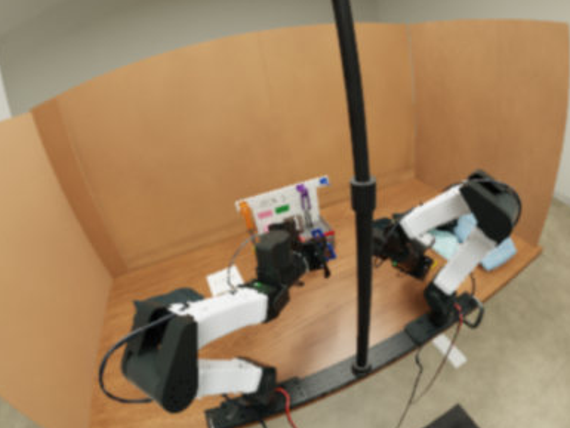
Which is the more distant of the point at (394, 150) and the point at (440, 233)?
the point at (394, 150)

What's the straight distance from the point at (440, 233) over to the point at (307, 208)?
0.510 metres

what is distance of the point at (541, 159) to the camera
0.688 metres

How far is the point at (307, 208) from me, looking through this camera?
1.053 metres

